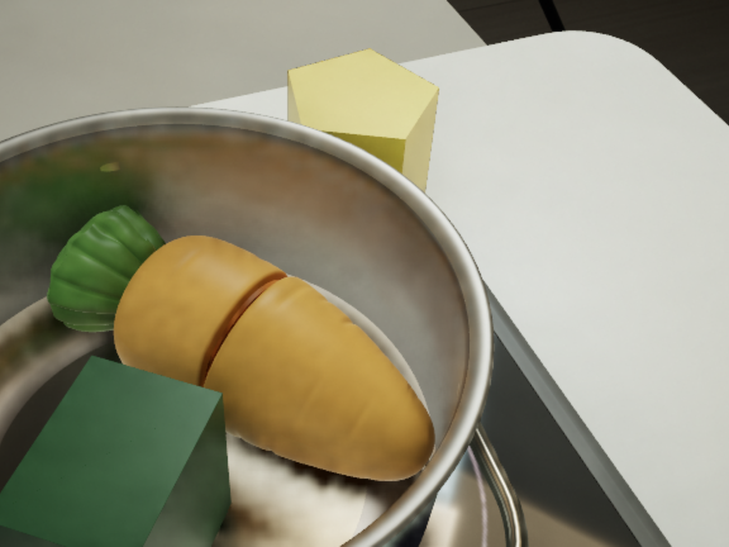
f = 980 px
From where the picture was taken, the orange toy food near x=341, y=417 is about 19 cm away.
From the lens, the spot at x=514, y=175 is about 30 cm away.
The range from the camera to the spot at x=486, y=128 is 31 cm.
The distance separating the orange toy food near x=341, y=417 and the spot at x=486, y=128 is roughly 15 cm.
